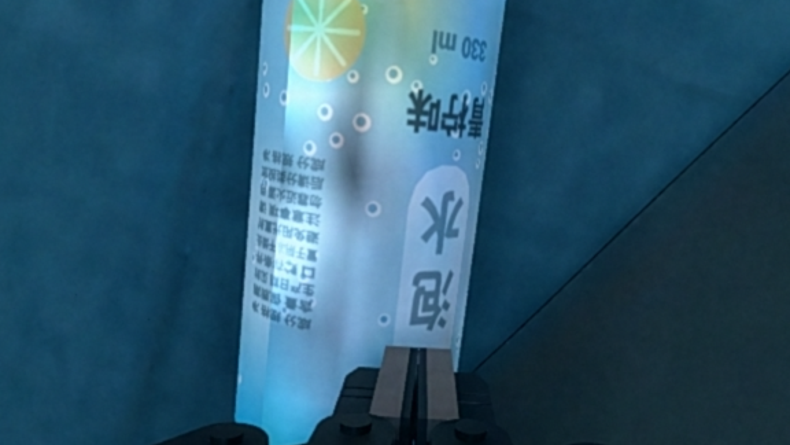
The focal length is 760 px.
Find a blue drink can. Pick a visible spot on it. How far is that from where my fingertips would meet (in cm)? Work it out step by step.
Where the fingertips would meet: pixel (415, 404), depth ≈ 15.3 cm
Blue drink can: pixel (338, 36), depth ≈ 15.3 cm
Forward = object depth - fingertip depth = 15.3 - 15.3 = 0.0 cm
Right of the fingertips ≈ -1.5 cm
Down from the fingertips ≈ -7.4 cm
Straight-line distance = √(forward² + right² + down²) = √(0.0² + (-1.5)² + (-7.4)²) = 7.6 cm
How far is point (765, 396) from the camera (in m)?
0.222
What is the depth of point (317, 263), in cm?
16.3
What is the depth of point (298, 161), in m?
0.161
